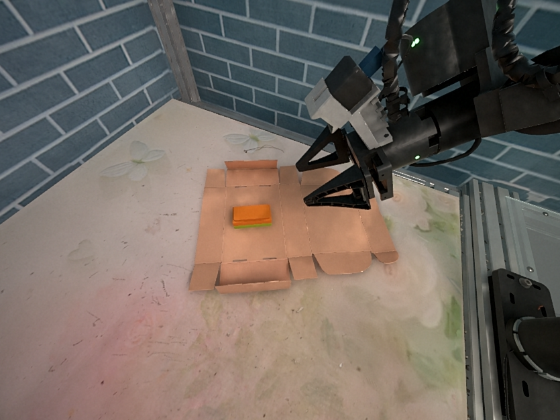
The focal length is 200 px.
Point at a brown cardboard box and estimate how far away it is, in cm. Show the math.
Location: (218, 241)
Endpoints: (199, 227), (384, 223)
Size in the image = √((384 - 199)² + (227 - 223)²) = 185 px
Actual size ≈ 31.9 cm
Distance from the camera = focal length × actual size / size in the image = 200 × 31.9 / 185 = 34.5 cm
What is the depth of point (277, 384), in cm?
23.9
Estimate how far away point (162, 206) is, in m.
0.355
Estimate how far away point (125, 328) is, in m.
0.259
